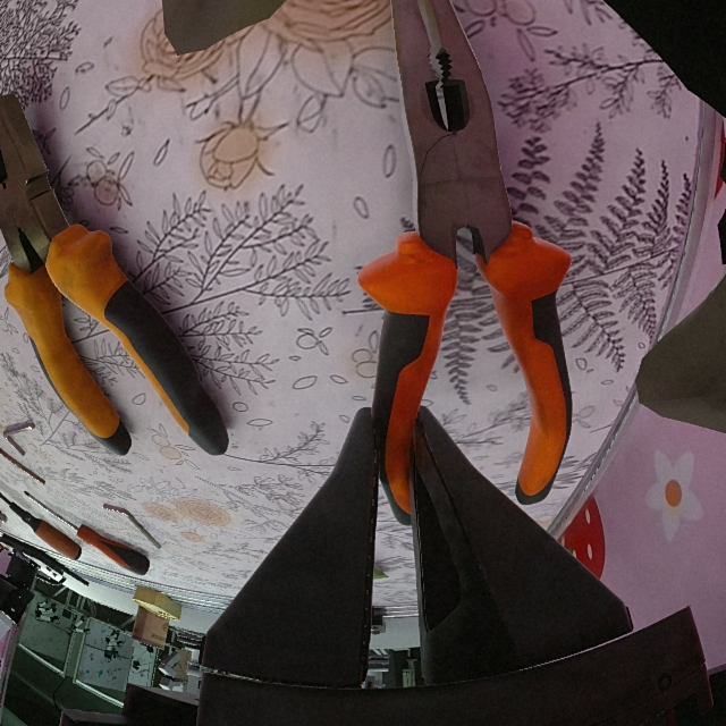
Need depth of the surface at <185, 463> from the camera. [centimeters]
I'd say 16.8 centimeters.
depth from camera for the yellow orange pliers at <57, 247>
[centimeters]
About 7.4 centimeters.
From the camera, how far is the screwdriver at <61, 540> in centimeters?
Looks like 28.2 centimeters.
Tell me which of the surface at <538, 201> and the surface at <207, 529> is more distant from the lens.
The surface at <207, 529>, it's more distant.
Say whether the surface at <592, 318> is located less than 4.8 centimeters from the camera that shot this.
No.
